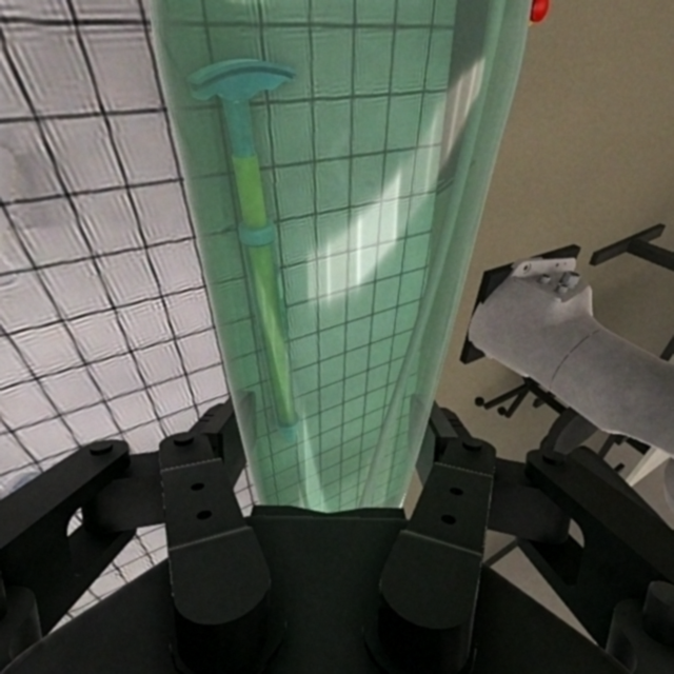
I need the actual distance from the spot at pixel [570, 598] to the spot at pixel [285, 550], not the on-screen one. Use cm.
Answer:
My estimate is 6.3 centimetres.
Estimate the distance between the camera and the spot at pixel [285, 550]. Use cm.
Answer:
Around 6.9 centimetres.
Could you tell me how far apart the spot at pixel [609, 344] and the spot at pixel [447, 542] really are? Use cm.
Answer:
Roughly 54.1 centimetres in a straight line.
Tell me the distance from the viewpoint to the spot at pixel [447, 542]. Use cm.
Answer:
6.3 centimetres or so.
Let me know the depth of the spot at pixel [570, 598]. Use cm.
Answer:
The depth is 8.5 centimetres.
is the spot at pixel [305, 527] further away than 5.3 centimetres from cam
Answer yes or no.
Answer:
Yes.
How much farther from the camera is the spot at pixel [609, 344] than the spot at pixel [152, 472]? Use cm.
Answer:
About 39.9 centimetres further away.
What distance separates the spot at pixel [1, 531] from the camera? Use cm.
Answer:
Around 7.0 centimetres.
